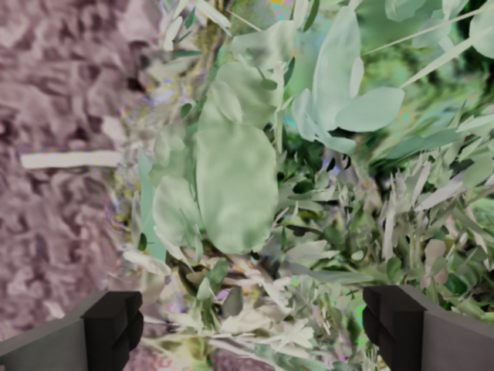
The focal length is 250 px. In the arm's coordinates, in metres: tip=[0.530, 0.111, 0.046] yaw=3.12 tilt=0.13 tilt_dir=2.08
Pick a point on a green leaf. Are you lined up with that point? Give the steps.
Green leaf: at (248, 160)
Where the gripper would land: (242, 228)
Gap right in the image ~ 0.006 m
Gap up in the image ~ 0.042 m
Image right, in the arm's axes = (cos(yaw), sin(yaw)) = (cos(3.12), sin(3.12)) = (-1.000, 0.022)
Image up, in the arm's axes = (-sin(yaw), cos(yaw)) = (-0.022, -1.000)
Move = gap right * image right + gap up * image up = 0.006 * (-1.000, 0.022) + 0.042 * (-0.022, -1.000) = (-0.007, -0.042) m
Goal = tip + move = (0.530, 0.111) + (-0.007, -0.042) = (0.523, 0.069) m
Distance to move = sqrt((-0.007)**2 + (-0.042)**2) = 0.043 m
Lined up (within 0.02 m)? 0.043 >= 0.02, so no
